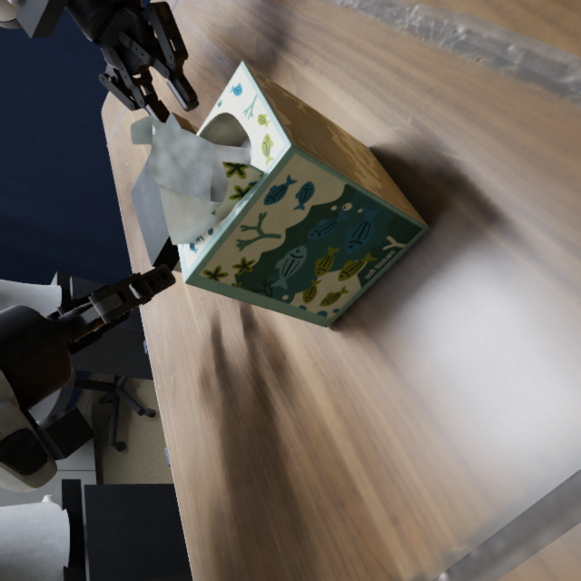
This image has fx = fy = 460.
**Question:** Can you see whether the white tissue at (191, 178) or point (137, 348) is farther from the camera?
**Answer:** Point (137, 348)

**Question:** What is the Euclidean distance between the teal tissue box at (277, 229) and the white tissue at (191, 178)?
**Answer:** ~7.2 centimetres

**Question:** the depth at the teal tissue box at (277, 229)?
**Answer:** ~28.3 centimetres

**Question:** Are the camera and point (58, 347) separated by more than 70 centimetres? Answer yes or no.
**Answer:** No

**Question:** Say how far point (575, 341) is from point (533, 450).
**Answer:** ~5.9 centimetres

